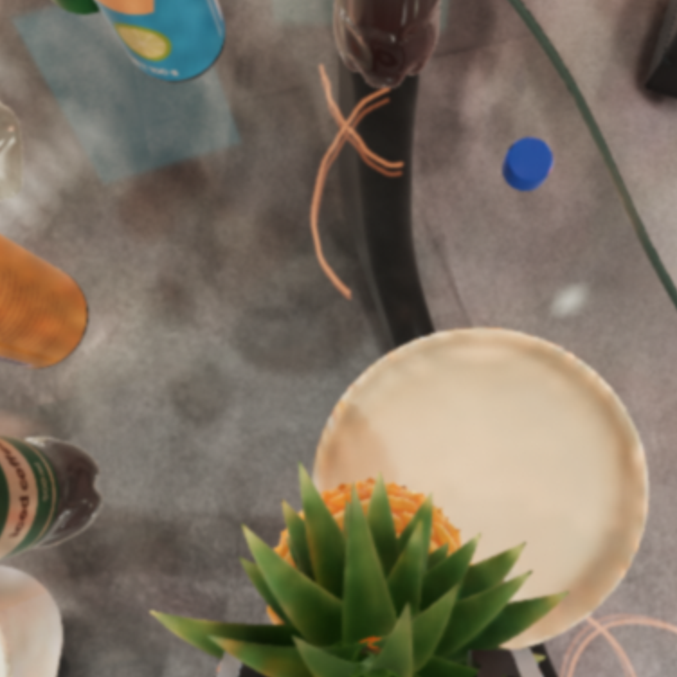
Pick the nearer of the spot at (544, 0) and the blue bottle cap at (526, 159).

blue bottle cap at (526, 159)

From the camera, how far is the spot at (170, 29) in m? Number only.

0.378

Identify the one closer to the camera: the spot at (233, 643) or the spot at (6, 631).

spot at (233, 643)

Is the spot at (29, 274) more distant from the camera than 0.2 metres? True or false?

True.

Please verify whether the lens is less than 0.15 metres from the spot at (510, 541). True or false?

False.

how far between the spot at (170, 29) and the blue bottle cap at (526, 159)
(Unit: m) Number only.

0.225

